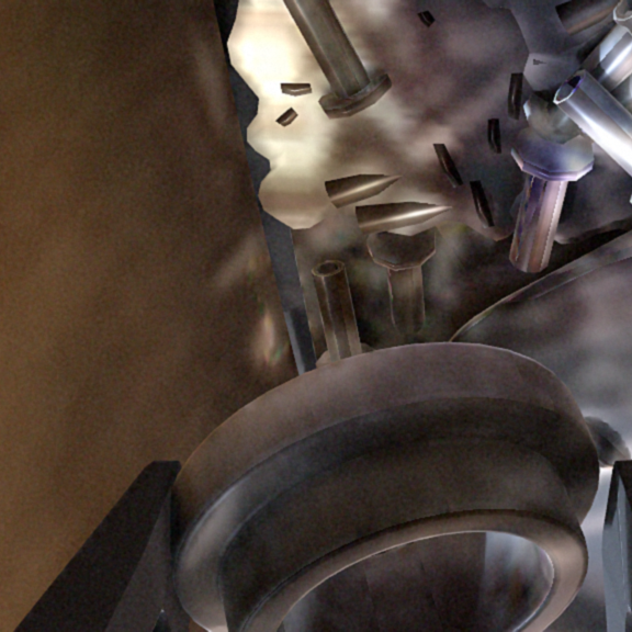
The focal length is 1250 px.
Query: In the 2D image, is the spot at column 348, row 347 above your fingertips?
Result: yes
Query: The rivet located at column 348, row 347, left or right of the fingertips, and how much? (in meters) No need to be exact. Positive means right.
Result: -0.01
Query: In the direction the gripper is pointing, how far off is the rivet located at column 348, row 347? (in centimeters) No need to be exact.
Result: 8
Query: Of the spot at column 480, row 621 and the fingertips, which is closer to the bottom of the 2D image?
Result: the spot at column 480, row 621
